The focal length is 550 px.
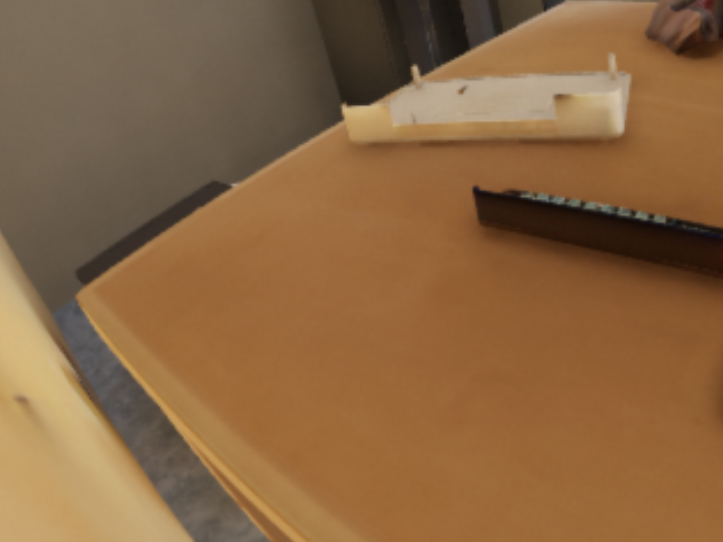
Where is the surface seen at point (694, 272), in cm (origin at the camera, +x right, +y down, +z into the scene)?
(11.4, 0.1, 16.5)

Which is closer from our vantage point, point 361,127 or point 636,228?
point 636,228

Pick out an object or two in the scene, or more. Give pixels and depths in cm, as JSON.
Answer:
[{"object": "white plastic cover", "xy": [446, 118], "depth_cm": 33.0}, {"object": "patterned cloth", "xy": [721, 14], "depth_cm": 33.3}, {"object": "side table", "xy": [476, 33], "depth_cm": 178.5}]

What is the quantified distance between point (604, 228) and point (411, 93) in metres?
0.242

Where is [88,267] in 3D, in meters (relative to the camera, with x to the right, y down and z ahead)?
(-0.681, -0.006, 1.254)

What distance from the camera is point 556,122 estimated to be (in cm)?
26.7

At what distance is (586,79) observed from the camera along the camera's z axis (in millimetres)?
330

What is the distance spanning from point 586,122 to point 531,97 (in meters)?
0.075

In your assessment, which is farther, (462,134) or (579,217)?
(462,134)

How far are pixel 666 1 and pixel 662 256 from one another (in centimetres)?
32.4

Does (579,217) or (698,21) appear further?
(698,21)

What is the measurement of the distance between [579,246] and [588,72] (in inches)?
7.96

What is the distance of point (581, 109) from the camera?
25.5 centimetres

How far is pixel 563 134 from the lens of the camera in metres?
0.269

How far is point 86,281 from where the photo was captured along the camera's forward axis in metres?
1.195

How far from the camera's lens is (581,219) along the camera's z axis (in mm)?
187

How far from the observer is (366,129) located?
12.84 inches

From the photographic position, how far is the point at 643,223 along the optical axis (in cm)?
16.9
